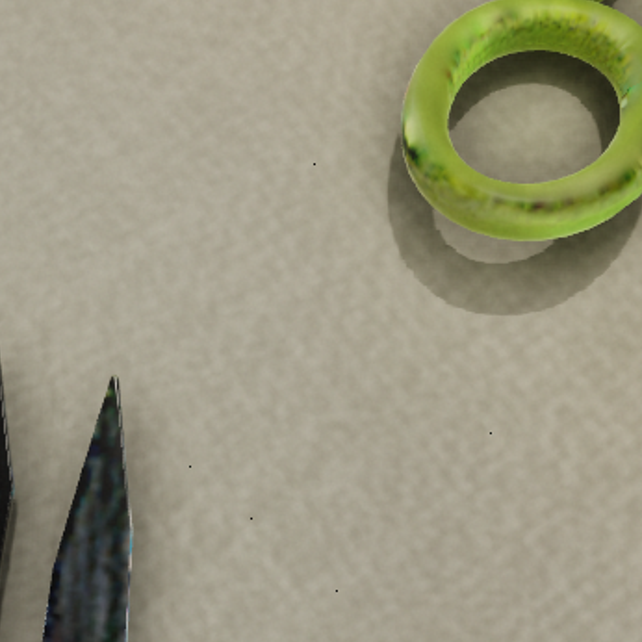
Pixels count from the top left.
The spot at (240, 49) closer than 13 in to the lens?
yes
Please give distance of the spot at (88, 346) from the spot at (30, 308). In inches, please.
0.3 in
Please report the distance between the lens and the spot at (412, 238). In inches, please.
5.5 in
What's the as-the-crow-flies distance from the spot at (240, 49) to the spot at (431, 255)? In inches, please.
1.4 in
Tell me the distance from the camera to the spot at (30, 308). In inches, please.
5.4 in
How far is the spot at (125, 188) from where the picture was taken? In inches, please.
5.6 in
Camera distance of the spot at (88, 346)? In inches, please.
5.3 in
